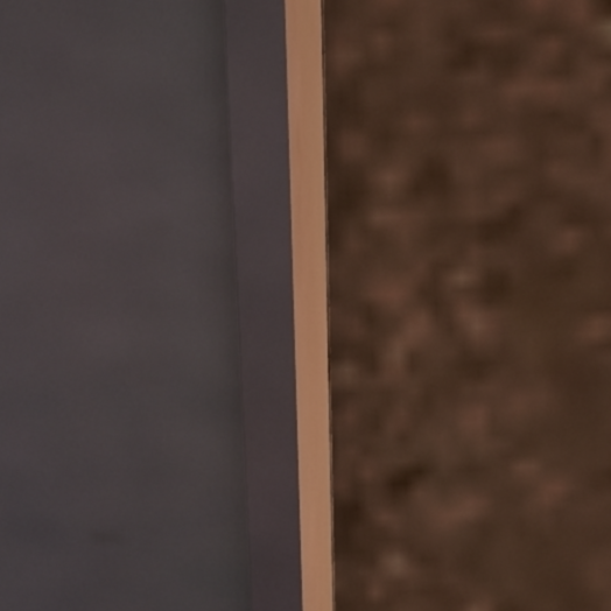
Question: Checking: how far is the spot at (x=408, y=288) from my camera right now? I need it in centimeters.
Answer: About 10.8 centimeters from the camera.

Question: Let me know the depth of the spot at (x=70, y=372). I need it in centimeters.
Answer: Around 7.5 centimeters.

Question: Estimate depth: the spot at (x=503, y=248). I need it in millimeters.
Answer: 106 millimeters.

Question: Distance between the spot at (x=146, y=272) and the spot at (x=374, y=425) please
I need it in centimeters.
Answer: 4.4 centimeters or so.

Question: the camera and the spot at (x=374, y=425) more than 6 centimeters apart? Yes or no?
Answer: Yes

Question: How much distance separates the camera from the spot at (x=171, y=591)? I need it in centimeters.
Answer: 7.9 centimeters from the camera.

